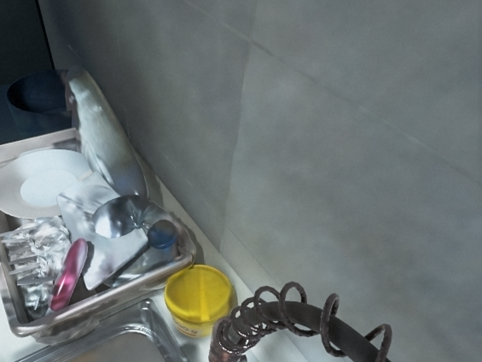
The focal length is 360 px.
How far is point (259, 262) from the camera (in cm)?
58.1
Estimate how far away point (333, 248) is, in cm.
42.3
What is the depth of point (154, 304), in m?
0.711
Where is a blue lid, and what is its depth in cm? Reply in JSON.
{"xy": [158, 239], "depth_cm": 66.6}
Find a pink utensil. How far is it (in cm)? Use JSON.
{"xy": [64, 283], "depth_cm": 57.8}
